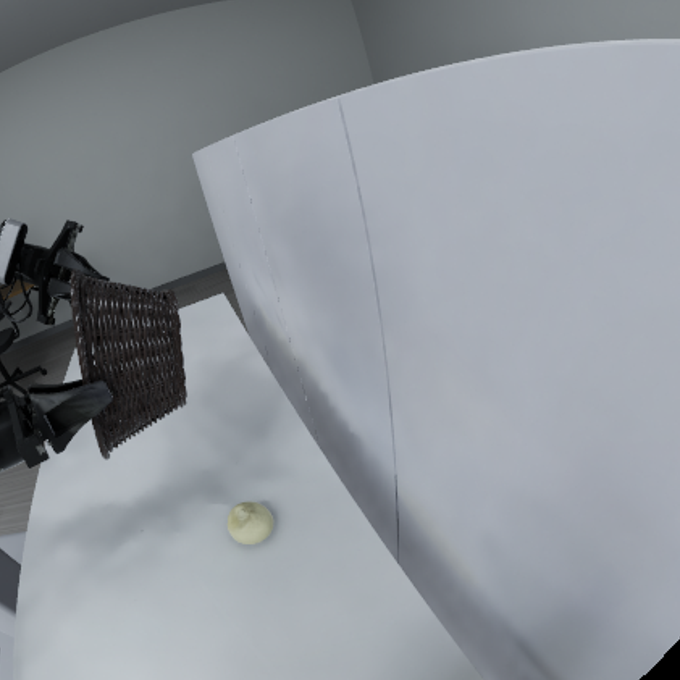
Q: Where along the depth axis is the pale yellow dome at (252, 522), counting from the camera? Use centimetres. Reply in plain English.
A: I'd estimate 43.9 cm.
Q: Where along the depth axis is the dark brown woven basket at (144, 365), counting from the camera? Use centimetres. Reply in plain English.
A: I'd estimate 32.4 cm.
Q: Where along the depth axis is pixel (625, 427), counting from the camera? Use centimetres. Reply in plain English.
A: I'd estimate 14.7 cm.
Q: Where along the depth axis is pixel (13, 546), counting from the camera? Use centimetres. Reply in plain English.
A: I'd estimate 75.9 cm.
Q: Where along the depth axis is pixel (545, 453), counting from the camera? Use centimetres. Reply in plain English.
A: I'd estimate 21.1 cm.
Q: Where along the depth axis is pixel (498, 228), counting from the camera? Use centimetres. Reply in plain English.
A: I'd estimate 18.2 cm.
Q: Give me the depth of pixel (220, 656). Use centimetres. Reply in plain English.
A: Roughly 30.7 cm from the viewpoint.
